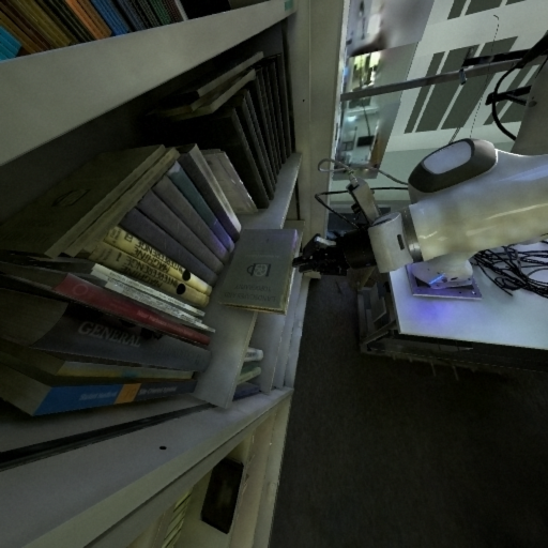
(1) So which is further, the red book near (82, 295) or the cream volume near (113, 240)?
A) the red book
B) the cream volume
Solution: B
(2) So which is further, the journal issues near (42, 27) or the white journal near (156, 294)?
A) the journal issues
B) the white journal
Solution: B
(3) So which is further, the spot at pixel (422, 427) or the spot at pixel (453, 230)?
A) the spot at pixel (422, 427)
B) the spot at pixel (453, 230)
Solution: A
